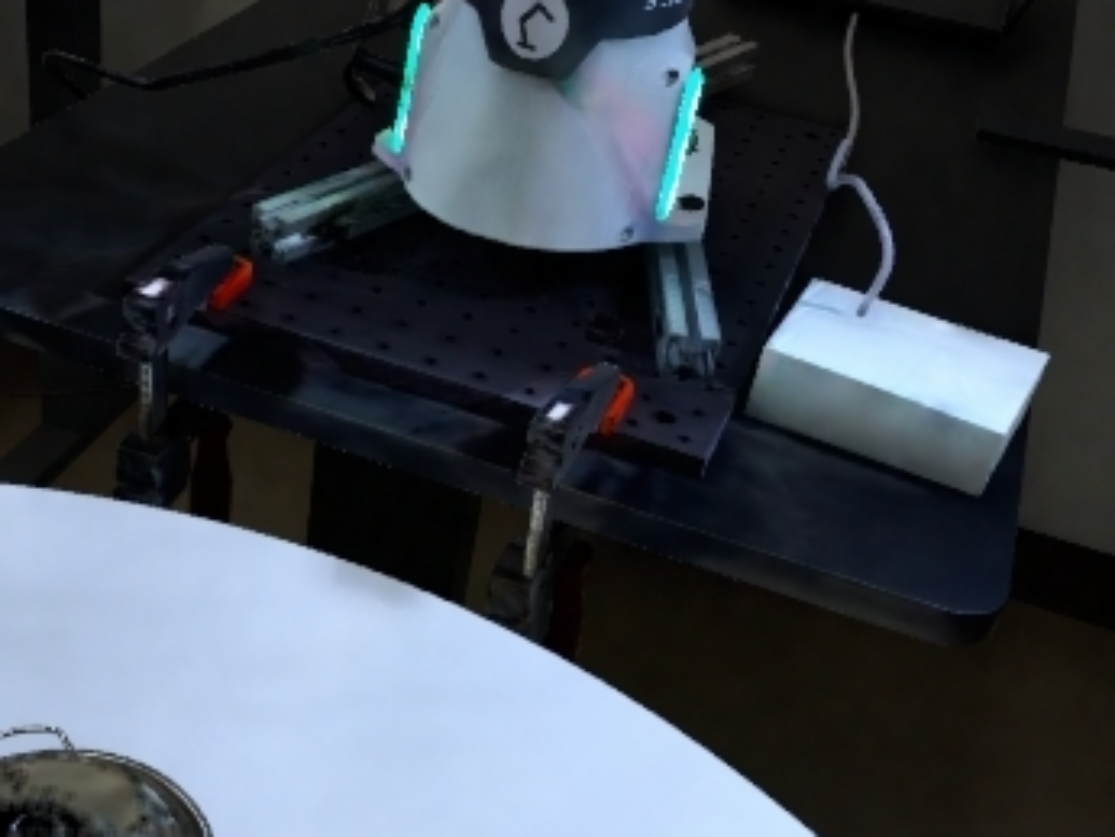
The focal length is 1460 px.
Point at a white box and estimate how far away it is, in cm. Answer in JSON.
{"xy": [971, 415], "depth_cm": 67.2}
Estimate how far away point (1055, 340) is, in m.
1.728
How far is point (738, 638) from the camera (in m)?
1.795
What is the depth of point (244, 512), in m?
1.883
